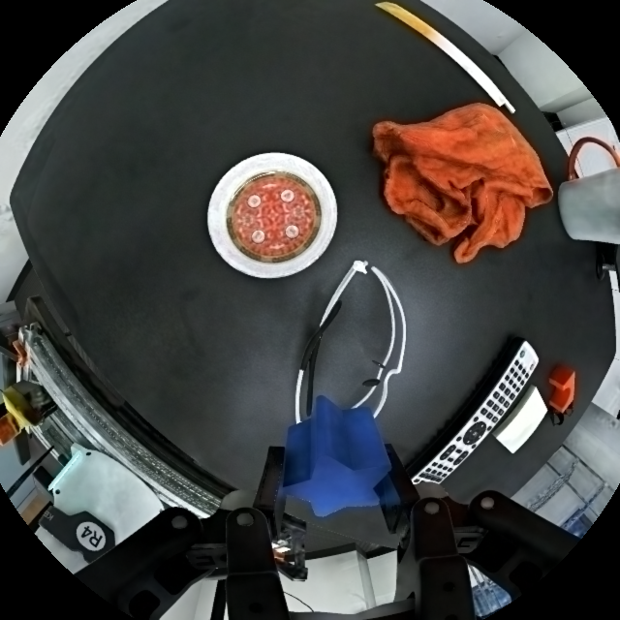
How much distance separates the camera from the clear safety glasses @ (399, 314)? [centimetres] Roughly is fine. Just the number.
17
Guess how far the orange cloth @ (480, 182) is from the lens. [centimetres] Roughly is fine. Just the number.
14
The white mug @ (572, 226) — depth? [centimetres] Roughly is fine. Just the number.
15
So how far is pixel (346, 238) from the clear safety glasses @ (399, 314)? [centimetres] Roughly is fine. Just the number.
7
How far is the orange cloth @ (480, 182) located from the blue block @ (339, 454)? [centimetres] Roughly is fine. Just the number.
21
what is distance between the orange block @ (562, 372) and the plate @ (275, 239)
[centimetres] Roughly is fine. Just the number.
37
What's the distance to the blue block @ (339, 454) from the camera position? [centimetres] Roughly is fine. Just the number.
8
